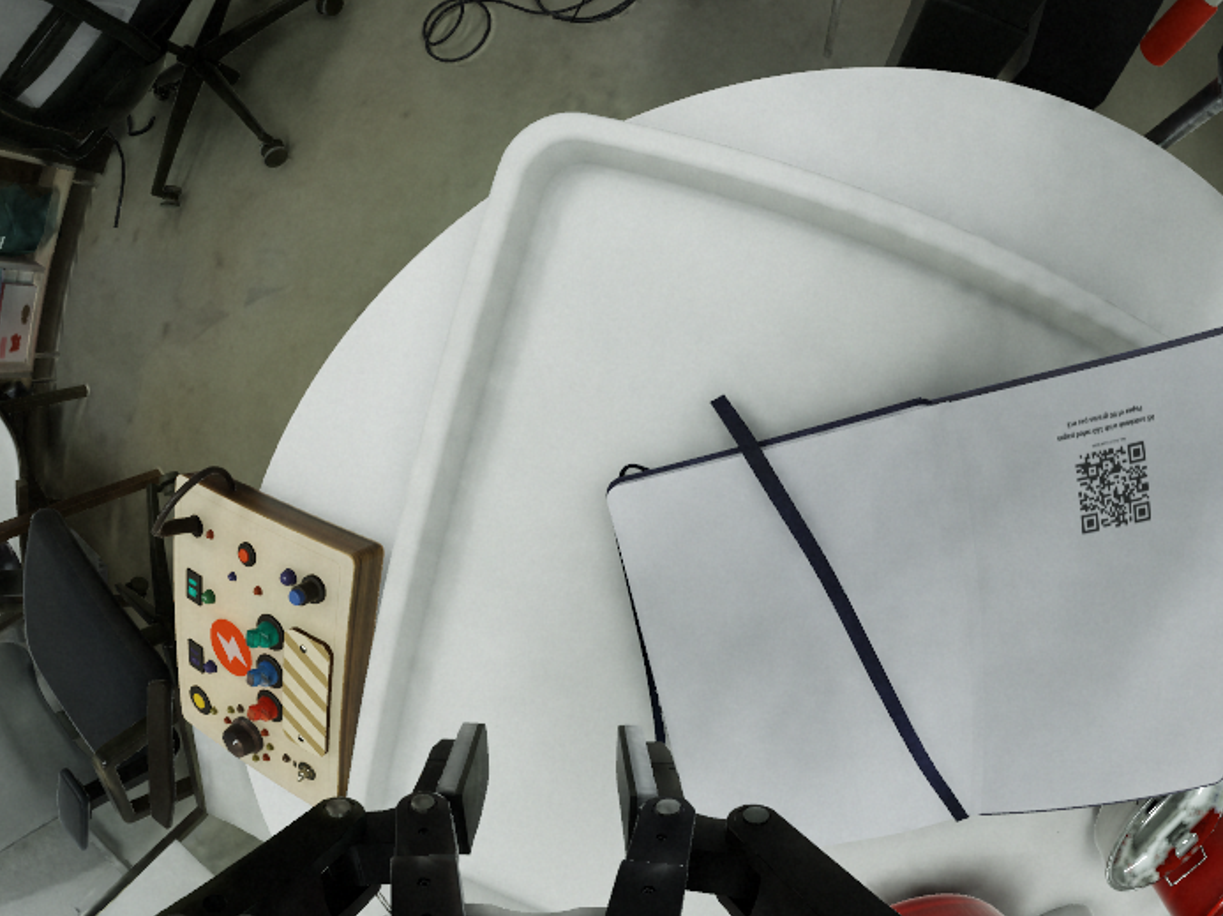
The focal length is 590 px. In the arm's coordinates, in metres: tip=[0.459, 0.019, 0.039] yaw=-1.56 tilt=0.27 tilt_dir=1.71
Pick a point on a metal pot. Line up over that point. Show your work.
Metal pot: at (1110, 828)
Spot straight below the gripper: (625, 612)
Offset right in the image ≈ 0.292 m
Offset up in the image ≈ -0.129 m
Image right, in the arm's axes = (cos(yaw), sin(yaw)) = (cos(-1.56), sin(-1.56)) = (0.011, -1.000)
Image up, in the arm's axes = (-sin(yaw), cos(yaw)) = (1.000, 0.011)
Move = offset right × image right + offset up × image up = 0.292 × (0.011, -1.000) + (-0.129) × (1.000, 0.011) = (-0.126, -0.293) m
New position = tip + move = (0.459, 0.019) + (-0.126, -0.293) = (0.333, -0.274) m
Distance to move = √((-0.126)² + (-0.293)²) = 0.319 m
Lined up already (within 0.02 m)? 0.319 ≥ 0.02, so no
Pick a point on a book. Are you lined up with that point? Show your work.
Book: at (1068, 519)
Spot straight below the gripper: (625, 612)
Offset right in the image ≈ 0.188 m
Offset up in the image ≈ 0.056 m
Image right, in the arm's axes = (cos(yaw), sin(yaw)) = (cos(-1.56), sin(-1.56)) = (0.011, -1.000)
Image up, in the arm's axes = (-sin(yaw), cos(yaw)) = (1.000, 0.011)
Move = offset right × image right + offset up × image up = 0.188 × (0.011, -1.000) + 0.056 × (1.000, 0.011) = (0.058, -0.187) m
New position = tip + move = (0.459, 0.019) + (0.058, -0.187) = (0.517, -0.168) m
Distance to move = √(0.058² + (-0.187)²) = 0.196 m
Lined up (within 0.02 m)? 0.196 ≥ 0.02, so no
